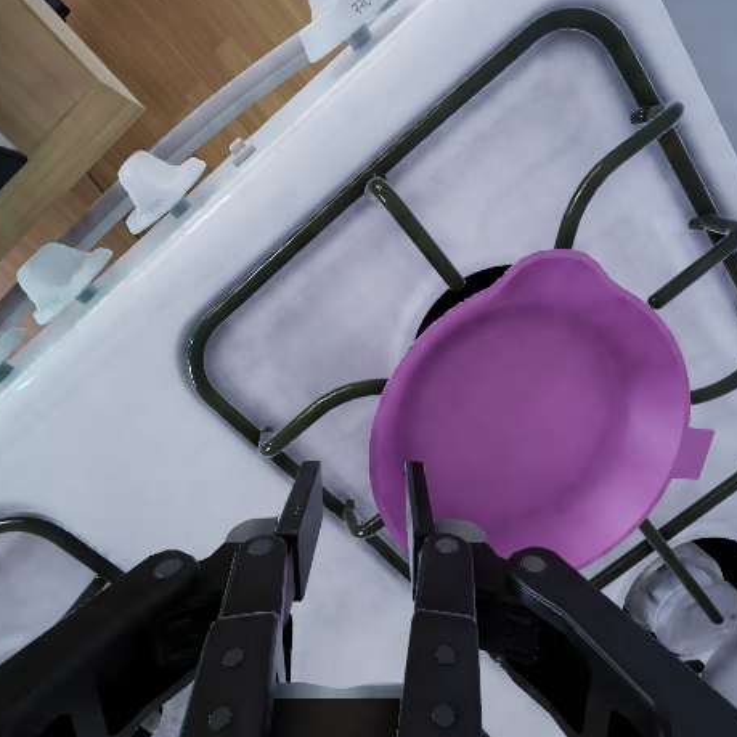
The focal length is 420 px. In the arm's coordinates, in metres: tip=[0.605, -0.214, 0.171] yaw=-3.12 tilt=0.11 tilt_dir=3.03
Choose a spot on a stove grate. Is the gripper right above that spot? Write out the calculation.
Stove grate: pixel (732, 232)
Going straight down, the gripper lands at: (355, 395)
Gap right in the image ≈ 0.153 m
Gap up in the image ≈ 0.084 m
Image right, in the arm's axes = (cos(yaw), sin(yaw)) = (cos(-3.12), sin(-3.12)) = (-1.000, -0.022)
Image up, in the arm's axes = (-sin(yaw), cos(yaw)) = (0.022, -1.000)
Move = gap right × image right + gap up × image up = 0.153 × (-1.000, -0.022) + 0.084 × (0.022, -1.000) = (-0.151, -0.087) m
New position = tip + move = (0.605, -0.214) + (-0.151, -0.087) = (0.454, -0.301) m
Distance to move = √((-0.151)² + (-0.087)²) = 0.174 m
Lined up (within 0.02 m)? 0.174 ≥ 0.02, so no
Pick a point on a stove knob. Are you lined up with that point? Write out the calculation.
Stove knob: pixel (154, 199)
Going straight down, the gripper lands at: (355, 395)
Gap right in the image ≈ -0.094 m
Gap up in the image ≈ 0.100 m
Image right, in the arm's axes = (cos(yaw), sin(yaw)) = (cos(-3.12), sin(-3.12)) = (-1.000, -0.022)
Image up, in the arm's axes = (-sin(yaw), cos(yaw)) = (0.022, -1.000)
Move = gap right × image right + gap up × image up = -0.094 × (-1.000, -0.022) + 0.100 × (0.022, -1.000) = (0.096, -0.098) m
New position = tip + move = (0.605, -0.214) + (0.096, -0.098) = (0.701, -0.312) m
Distance to move = √(0.096² + (-0.098)²) = 0.137 m
Lined up (within 0.02 m)? 0.137 ≥ 0.02, so no
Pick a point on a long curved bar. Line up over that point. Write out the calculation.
Long curved bar: pixel (188, 143)
Going straight down, the gripper lands at: (355, 395)
Gap right in the image ≈ -0.111 m
Gap up in the image ≈ 0.145 m
Image right, in the arm's axes = (cos(yaw), sin(yaw)) = (cos(-3.12), sin(-3.12)) = (-1.000, -0.022)
Image up, in the arm's axes = (-sin(yaw), cos(yaw)) = (0.022, -1.000)
Move = gap right × image right + gap up × image up = -0.111 × (-1.000, -0.022) + 0.145 × (0.022, -1.000) = (0.114, -0.143) m
New position = tip + move = (0.605, -0.214) + (0.114, -0.143) = (0.719, -0.357) m
Distance to move = √(0.114² + (-0.143)²) = 0.183 m
Lined up already (within 0.02 m)? 0.183 ≥ 0.02, so no
